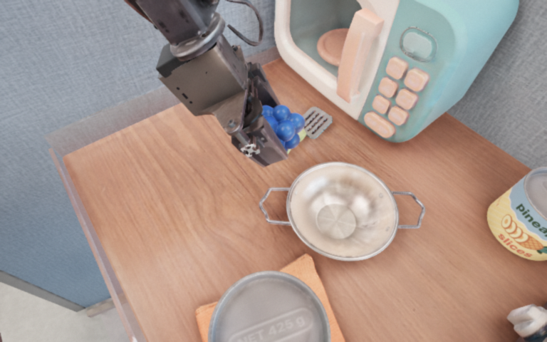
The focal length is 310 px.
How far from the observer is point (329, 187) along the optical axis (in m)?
0.314

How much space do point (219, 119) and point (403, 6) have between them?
0.588ft

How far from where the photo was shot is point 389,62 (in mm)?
291

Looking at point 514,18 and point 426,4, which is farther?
point 514,18

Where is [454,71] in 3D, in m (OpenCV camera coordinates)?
(0.150, -0.083, 0.261)

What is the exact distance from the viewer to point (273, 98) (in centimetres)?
27.2

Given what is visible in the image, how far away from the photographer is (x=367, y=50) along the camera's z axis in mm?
291

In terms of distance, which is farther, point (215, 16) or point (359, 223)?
point (359, 223)

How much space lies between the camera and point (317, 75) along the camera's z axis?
389 mm

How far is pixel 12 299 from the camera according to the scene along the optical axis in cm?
89.7

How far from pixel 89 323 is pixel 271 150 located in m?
0.909

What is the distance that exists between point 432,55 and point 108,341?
0.985m

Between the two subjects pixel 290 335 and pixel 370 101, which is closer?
pixel 290 335

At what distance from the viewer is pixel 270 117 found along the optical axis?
0.256 m

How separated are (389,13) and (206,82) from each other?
0.567 ft

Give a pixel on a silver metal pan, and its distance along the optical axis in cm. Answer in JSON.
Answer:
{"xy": [352, 211], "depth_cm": 30.6}

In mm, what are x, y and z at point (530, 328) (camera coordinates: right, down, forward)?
(183, 112, 223)

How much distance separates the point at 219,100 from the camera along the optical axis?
8.84 inches
